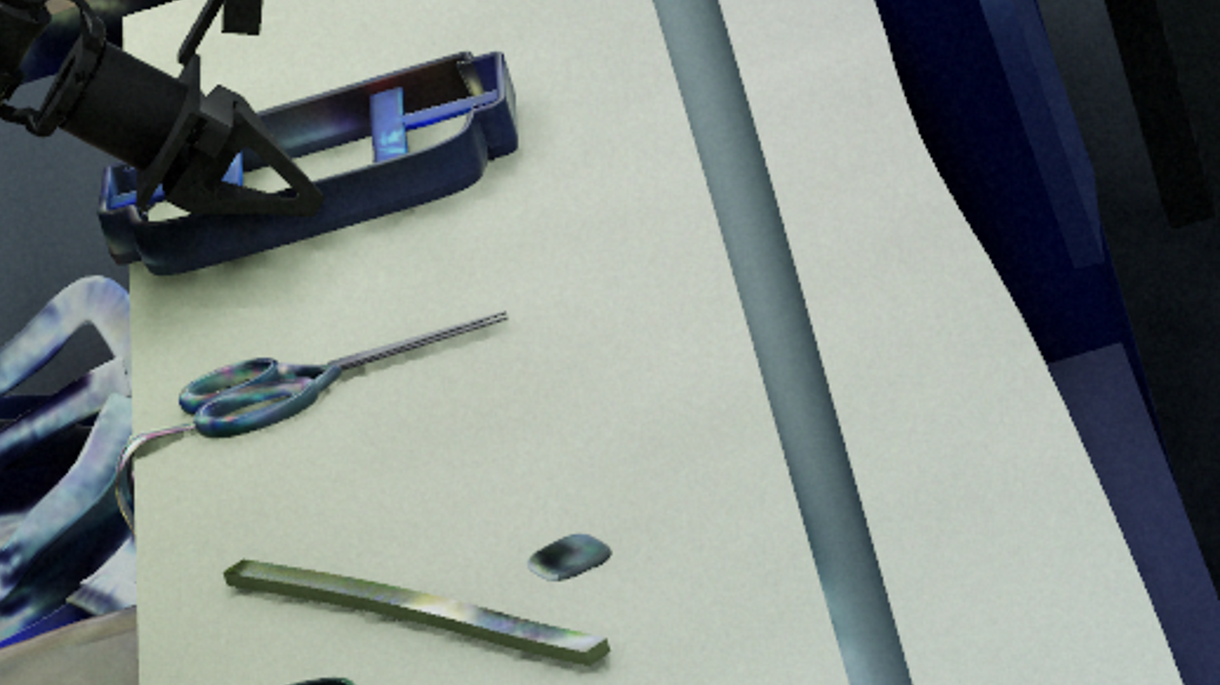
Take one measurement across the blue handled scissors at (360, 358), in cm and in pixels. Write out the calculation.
Actual span ≈ 18.2 cm
Edge pixels: (191, 415), (504, 310)
Apparent span = √((504 - 191)² + (415 - 310)²) = 330 px
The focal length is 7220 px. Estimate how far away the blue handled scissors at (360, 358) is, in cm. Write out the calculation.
Depth = focal length × actual span / apparent span = 7220 × 18.2 / 330 = 398.2 cm
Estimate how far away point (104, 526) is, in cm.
589.7
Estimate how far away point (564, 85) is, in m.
4.291
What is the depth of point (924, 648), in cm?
343.1
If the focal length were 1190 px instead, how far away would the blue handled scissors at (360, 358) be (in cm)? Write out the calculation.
Depth = focal length × actual span / apparent span = 1190 × 18.2 / 330 = 65.6 cm
